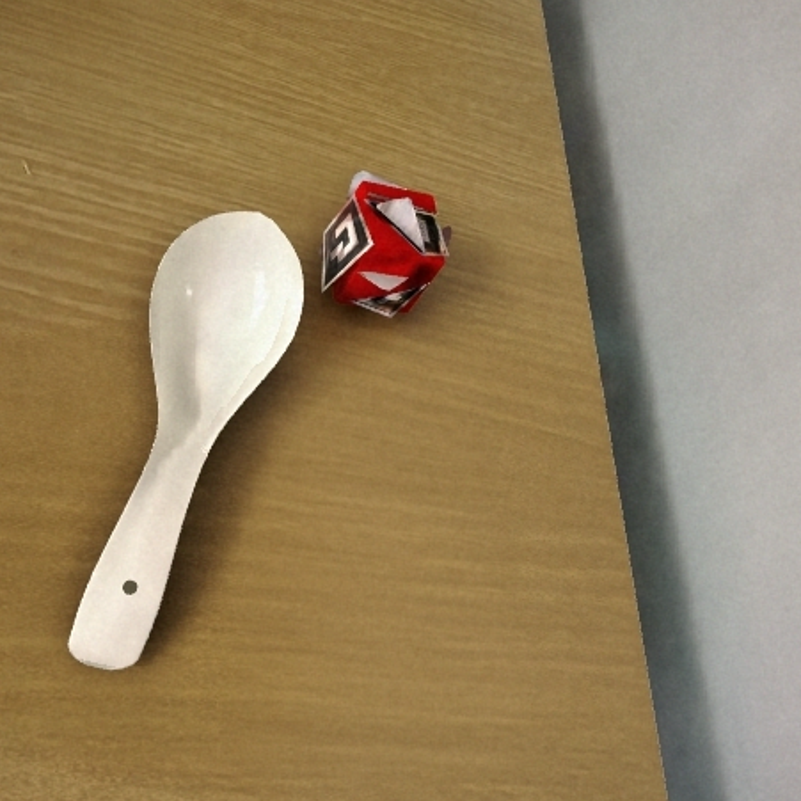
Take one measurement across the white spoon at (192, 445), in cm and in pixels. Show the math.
Real size ≈ 13.3 cm
Opposite edges: (145, 644), (248, 211)
Size in pixels = sqrt((248 - 145)^2 + (644 - 211)^2) = 445 px
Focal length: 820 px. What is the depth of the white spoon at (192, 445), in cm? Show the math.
Distance from the camera = focal length * real size / size in pixels = 820 * 13.3 / 445 = 24.5 cm
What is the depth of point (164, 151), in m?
0.29
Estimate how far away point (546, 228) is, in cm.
34.8
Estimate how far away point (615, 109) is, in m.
0.48
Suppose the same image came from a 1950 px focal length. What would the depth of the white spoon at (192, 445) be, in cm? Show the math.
Distance from the camera = focal length * real size / size in pixels = 1950 * 13.3 / 445 = 58.3 cm
